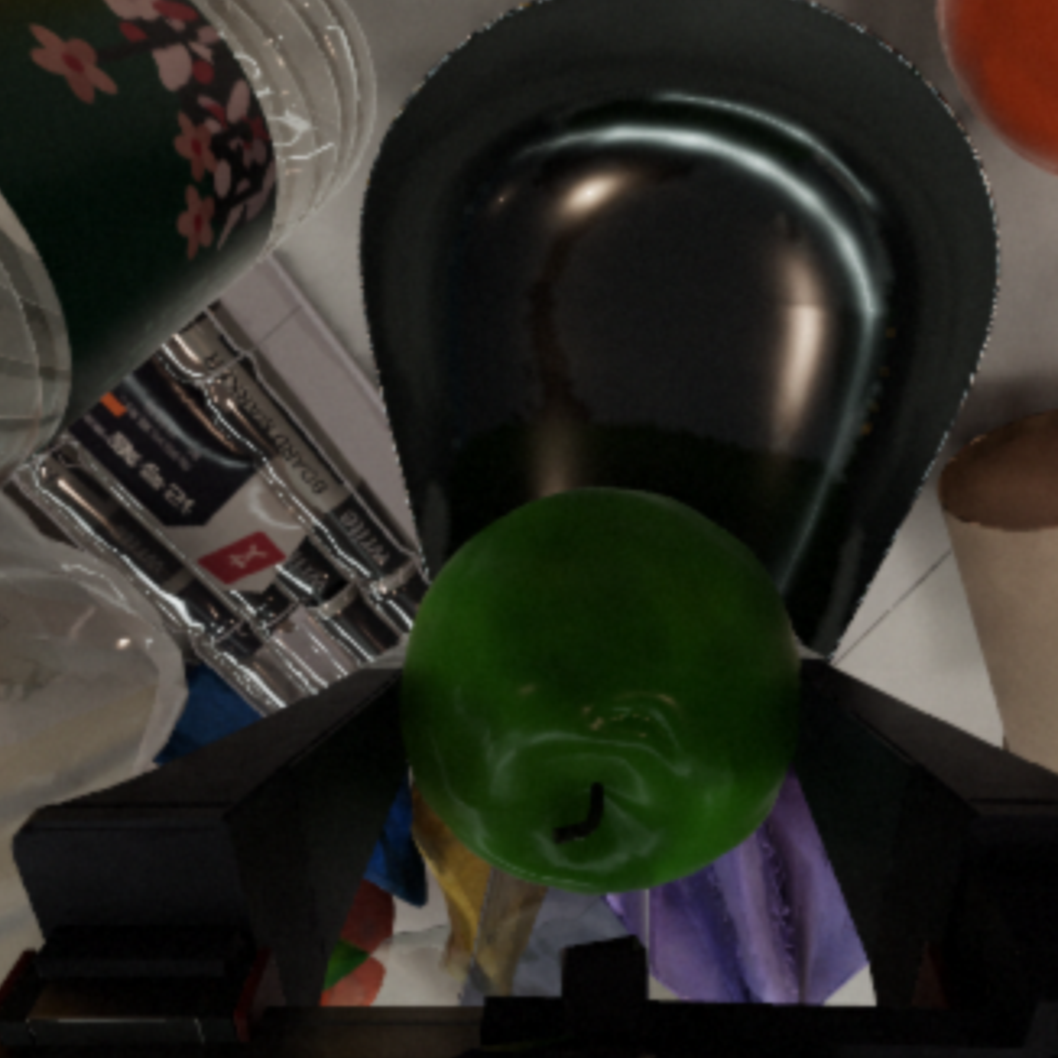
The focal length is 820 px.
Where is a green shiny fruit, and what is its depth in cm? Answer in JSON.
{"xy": [569, 618], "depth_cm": 14.0}
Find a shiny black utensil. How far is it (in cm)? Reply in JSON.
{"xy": [611, 258], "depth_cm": 19.9}
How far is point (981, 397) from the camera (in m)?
0.22
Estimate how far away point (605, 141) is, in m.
0.19
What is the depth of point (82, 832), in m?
0.10
